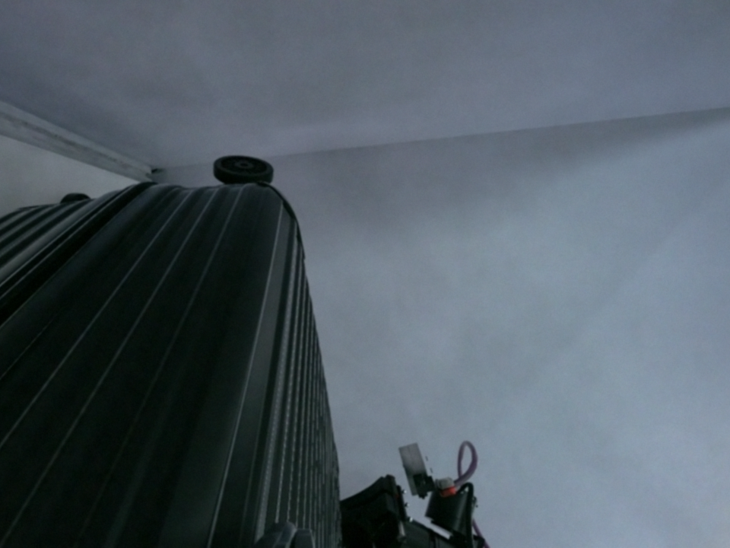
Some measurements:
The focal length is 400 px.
Operator: Can you tell how far the point at (58,448) is from the camera (inches)? Digits only.
Robot: 4.1
Operator: In terms of distance to the camera, which is greater: the point at (163,538) or the point at (229,264)?
Robot: point at (229,264)
Operator: Need the farther of the point at (5,114) and the point at (184,281) from the camera.
Robot: point at (5,114)
Operator: How far from the camera would you say the point at (300,370) is (inches)? Digits only.
Robot: 9.6
Operator: What distance is the point at (78,196) from the camera at (inches)? Digits only.
Robot: 13.2
